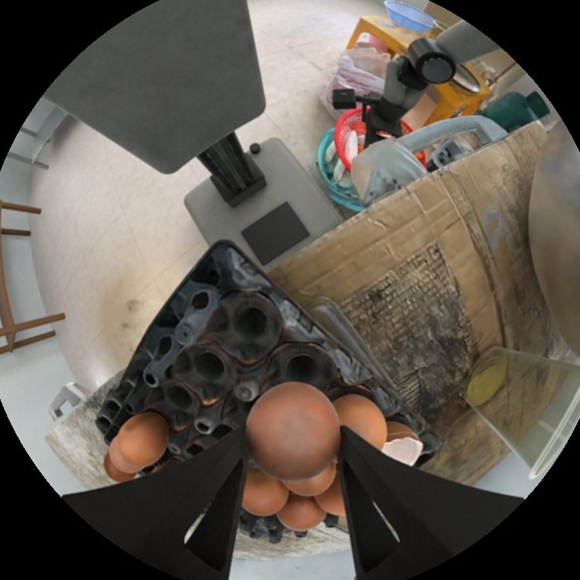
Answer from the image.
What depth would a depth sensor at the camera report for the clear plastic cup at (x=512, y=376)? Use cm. Depth: 10.8 centimeters.
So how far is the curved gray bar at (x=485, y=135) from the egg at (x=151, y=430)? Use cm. It comes to 48.2 centimeters.
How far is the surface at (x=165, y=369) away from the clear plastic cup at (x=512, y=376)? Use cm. Straight line: 27.6 centimeters.
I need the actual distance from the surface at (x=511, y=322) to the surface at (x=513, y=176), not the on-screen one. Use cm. The distance is about 18.9 centimeters.
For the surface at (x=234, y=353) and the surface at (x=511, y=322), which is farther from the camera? That's the surface at (x=511, y=322).
